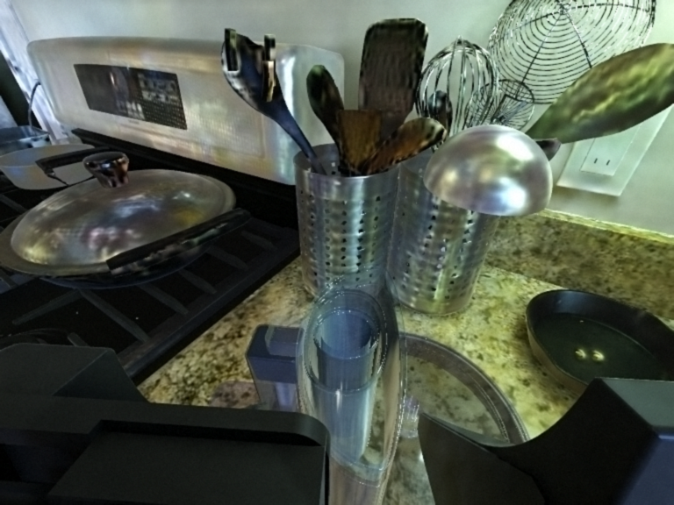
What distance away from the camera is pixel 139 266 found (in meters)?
0.265

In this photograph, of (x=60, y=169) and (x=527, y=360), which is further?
(x=60, y=169)

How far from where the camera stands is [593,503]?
0.161ft

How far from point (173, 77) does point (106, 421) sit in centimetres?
55.5

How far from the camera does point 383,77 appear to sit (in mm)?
319

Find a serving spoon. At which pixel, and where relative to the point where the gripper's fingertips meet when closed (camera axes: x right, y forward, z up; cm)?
(612, 107), offset (21.1, 8.5, 19.4)

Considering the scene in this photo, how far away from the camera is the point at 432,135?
0.835 ft

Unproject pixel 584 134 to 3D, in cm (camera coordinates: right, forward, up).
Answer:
(20.2, 24.4, 9.6)

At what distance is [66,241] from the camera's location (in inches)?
12.49

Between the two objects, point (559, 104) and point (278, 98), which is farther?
point (278, 98)

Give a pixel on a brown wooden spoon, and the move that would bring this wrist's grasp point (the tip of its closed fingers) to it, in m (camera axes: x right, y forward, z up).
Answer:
(397,143), offset (0.053, 0.134, 0.183)

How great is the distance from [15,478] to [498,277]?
501mm

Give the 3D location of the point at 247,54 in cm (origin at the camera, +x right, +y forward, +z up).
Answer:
(-8.9, 29.7, 19.6)

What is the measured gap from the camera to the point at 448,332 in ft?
1.201

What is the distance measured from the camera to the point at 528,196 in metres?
0.186

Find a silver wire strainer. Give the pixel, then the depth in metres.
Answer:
[645,11], 0.257 metres

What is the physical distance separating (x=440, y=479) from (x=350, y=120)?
308mm

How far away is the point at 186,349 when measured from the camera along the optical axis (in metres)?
0.345

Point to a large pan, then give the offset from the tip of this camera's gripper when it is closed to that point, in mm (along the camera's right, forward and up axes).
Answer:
(124, 266), offset (-186, 109, 69)

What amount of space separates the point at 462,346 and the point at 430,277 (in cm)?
8.9

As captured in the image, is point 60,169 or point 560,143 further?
point 60,169
